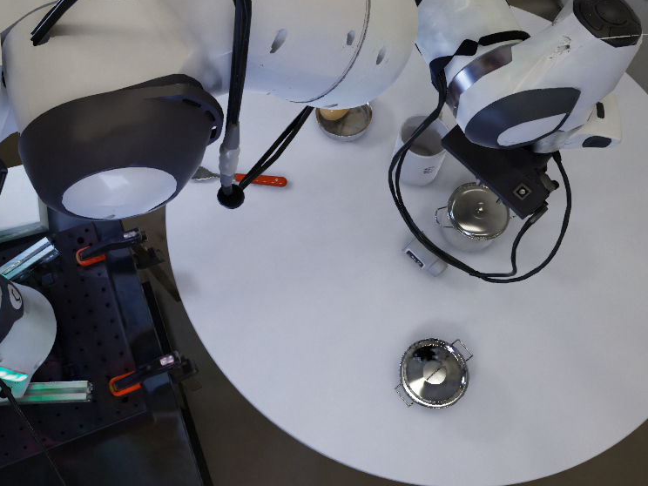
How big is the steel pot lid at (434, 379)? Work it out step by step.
True span ≈ 10.0 cm
Edge pixels: (434, 337), (434, 408)
Span in the image = 408 - 337 = 71 px
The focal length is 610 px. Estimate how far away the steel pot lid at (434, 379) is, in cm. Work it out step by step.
Depth = focal length * true span / span in the image = 610 * 10.0 / 71 = 85.9 cm
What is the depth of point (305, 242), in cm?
98.9
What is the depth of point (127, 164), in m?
0.336
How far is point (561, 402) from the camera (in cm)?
89.3
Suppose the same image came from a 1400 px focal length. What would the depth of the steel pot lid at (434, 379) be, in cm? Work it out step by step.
Depth = focal length * true span / span in the image = 1400 * 10.0 / 71 = 197.2 cm
